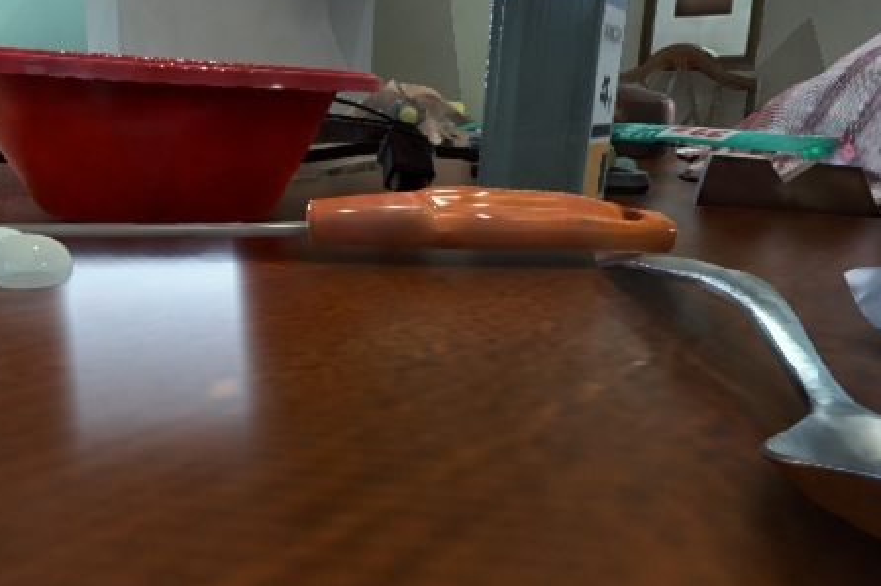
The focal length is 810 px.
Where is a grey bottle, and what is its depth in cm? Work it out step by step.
Location: (546, 36)
Edge pixels: (488, 44), (621, 57)
Size in pixels = √((621 − 488)² + (57 − 44)²) = 134 px
Real size ≈ 5.2 cm
Depth = focal length × real size ÷ size in pixels = 810 × 5.2 ÷ 134 = 31.4 cm
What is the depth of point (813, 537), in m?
0.083
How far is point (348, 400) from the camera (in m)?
0.116
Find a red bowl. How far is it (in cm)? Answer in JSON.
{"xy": [65, 126], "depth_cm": 21.9}
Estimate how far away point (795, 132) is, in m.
0.473
